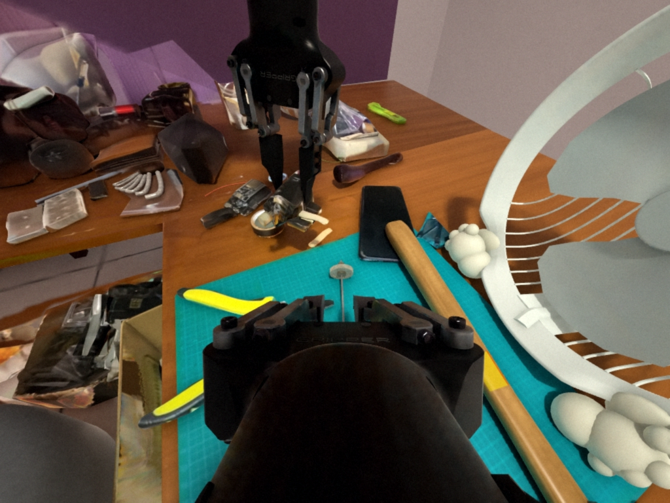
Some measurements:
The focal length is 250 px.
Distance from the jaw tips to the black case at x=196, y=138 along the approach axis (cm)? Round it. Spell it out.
twenty-one centimetres

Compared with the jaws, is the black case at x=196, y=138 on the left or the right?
left

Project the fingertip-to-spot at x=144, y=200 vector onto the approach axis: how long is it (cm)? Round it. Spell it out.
twenty centimetres

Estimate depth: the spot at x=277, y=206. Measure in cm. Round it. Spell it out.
twenty-four centimetres

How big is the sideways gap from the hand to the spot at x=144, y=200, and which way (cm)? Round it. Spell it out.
left: thirty centimetres

